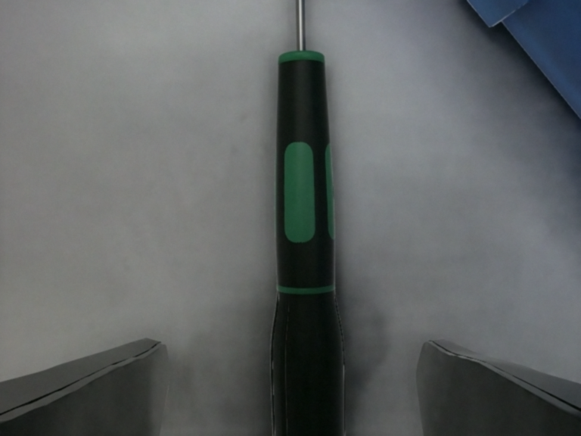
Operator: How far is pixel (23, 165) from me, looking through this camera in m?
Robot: about 0.124 metres
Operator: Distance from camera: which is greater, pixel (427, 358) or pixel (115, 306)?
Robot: pixel (115, 306)
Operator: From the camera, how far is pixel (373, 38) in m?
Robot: about 0.120 metres
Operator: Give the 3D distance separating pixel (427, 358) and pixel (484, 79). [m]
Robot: about 0.063 metres
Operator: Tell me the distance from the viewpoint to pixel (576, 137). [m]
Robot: about 0.122 metres
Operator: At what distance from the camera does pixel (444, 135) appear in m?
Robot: about 0.122 metres
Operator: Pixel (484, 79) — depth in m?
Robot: about 0.121 metres
